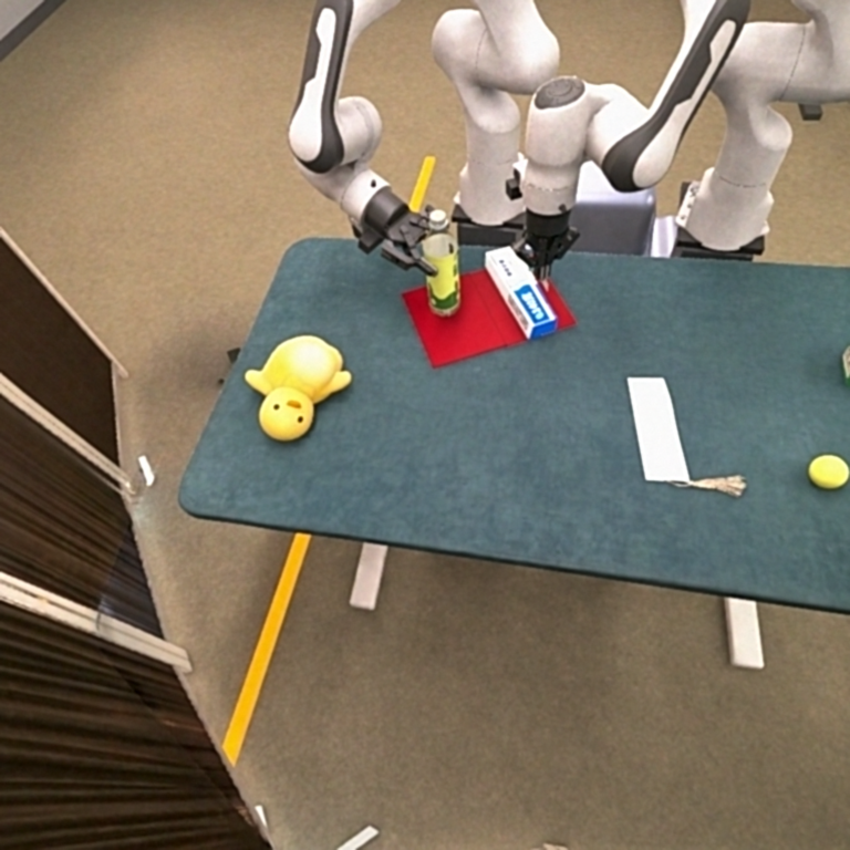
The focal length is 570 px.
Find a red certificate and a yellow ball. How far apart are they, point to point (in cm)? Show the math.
Red certificate: pixel (487, 310), depth: about 117.5 cm
Yellow ball: pixel (830, 467), depth: about 87.9 cm
Offset in the image plane: about 58.0 cm
Depth offset = 117.5 - 87.9 = 29.6 cm
Distance = sqrt(offset in the image plane^2 + depth offset^2) = sqrt(58.0^2 + 29.6^2) = 65.1 cm
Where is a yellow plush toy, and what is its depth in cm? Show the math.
Position in the image: (284, 407)
Opposite edges: (260, 415), (337, 352)
Size in pixels = sqrt((337 - 260)^2 + (415 - 352)^2) = 99 px
Real size: about 18.8 cm
Depth = focal length * real size / size in pixels = 570 * 18.8 / 99 = 108.2 cm
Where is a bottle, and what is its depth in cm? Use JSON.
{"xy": [445, 296], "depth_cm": 107.5}
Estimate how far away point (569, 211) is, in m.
0.944
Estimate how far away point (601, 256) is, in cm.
123.5
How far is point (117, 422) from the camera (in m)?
1.912
